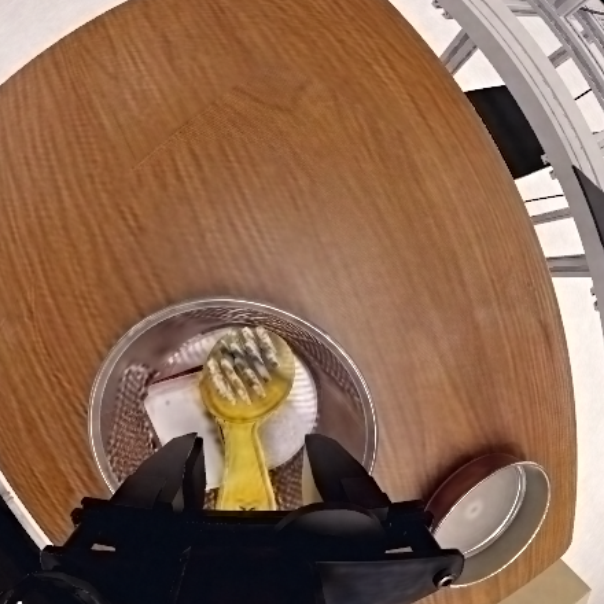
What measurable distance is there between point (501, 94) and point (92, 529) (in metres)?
0.571

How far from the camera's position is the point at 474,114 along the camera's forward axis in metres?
0.179

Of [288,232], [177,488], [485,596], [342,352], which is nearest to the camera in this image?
[177,488]

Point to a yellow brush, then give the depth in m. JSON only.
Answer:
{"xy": [258, 382], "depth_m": 0.145}

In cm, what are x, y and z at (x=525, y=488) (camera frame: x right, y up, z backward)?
(16.9, -12.6, -18.2)

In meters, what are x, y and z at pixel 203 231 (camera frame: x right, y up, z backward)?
(-0.048, 0.036, -0.162)

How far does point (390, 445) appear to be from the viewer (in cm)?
17.5

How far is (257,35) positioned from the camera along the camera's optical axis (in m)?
0.164

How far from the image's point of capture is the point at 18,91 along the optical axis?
145mm

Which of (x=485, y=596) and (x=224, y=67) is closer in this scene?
(x=224, y=67)

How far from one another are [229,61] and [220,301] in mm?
154

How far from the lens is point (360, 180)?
0.560 feet

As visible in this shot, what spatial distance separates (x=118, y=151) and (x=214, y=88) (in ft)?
0.210

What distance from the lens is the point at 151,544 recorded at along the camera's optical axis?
5.8 centimetres

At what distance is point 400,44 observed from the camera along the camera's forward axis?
0.570ft

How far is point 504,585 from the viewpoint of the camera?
19.4 centimetres

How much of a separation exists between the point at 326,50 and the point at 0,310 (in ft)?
0.836

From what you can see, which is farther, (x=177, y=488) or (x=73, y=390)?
(x=73, y=390)
